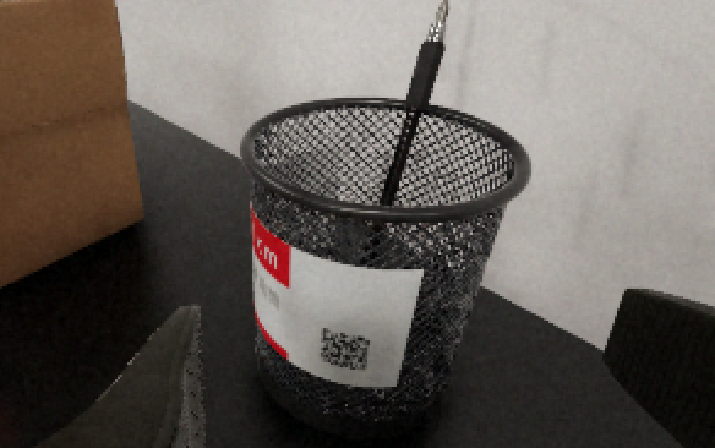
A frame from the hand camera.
<question>Report the depth value at the spot at (317, 277).</question>
<answer>14.7 centimeters</answer>
<question>What's the depth of the black mesh pen holder @ (351, 361) in this frame?</question>
<answer>16.2 centimeters</answer>
<question>the camera and the brown box @ (45, 106) more than 48 centimeters apart? True or false?</question>
<answer>false</answer>
<question>Measured from the camera, is the spot at (219, 331) farther than the spot at (601, 179)? True or false?</question>
<answer>false</answer>
<question>Measure the spot at (596, 211) to the black mesh pen holder @ (351, 361), straight line.</question>
<answer>15.2 centimeters</answer>
<question>I'd like to know which is nearer the camera: the spot at (681, 331) or the spot at (486, 412).</question>
<answer>the spot at (681, 331)</answer>
<question>Depth to the spot at (708, 351), please.</question>
<answer>11.7 centimeters</answer>
